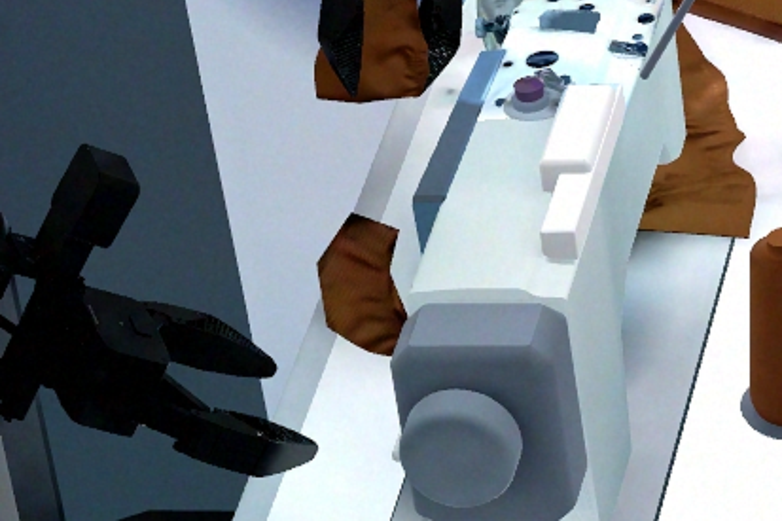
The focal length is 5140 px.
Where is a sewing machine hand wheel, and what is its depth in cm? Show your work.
Location: (457, 451)
Edges: (403, 429), (516, 467)
Size in the image = sqrt((516 - 403)**2 + (467 - 429)**2) = 119 px
True size ~ 7.6 cm
Depth = focal length * true size / size in the image = 5140 * 7.6 / 119 = 328.3 cm
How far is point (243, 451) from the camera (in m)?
3.101
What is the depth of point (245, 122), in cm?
444.0
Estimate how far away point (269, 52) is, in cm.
439.9
